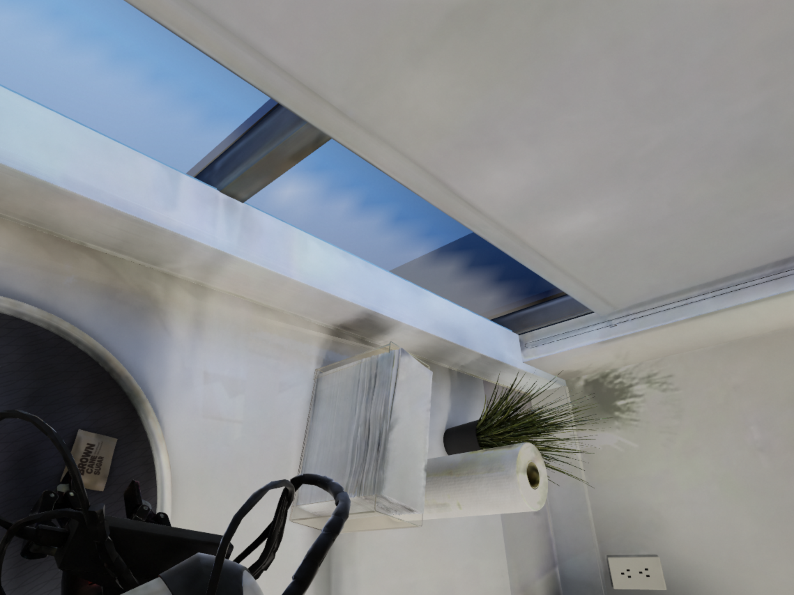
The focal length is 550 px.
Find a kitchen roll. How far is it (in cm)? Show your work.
Location: (507, 491)
Edge pixels: (481, 450), (486, 514)
Size in the image = sqrt((486 - 481)^2 + (514 - 450)^2) = 64 px
True size: about 10.0 cm
Depth = focal length * true size / size in the image = 550 * 10.0 / 64 = 85.9 cm
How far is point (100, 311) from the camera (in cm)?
71.1
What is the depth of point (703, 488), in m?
1.233
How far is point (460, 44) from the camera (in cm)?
54.6
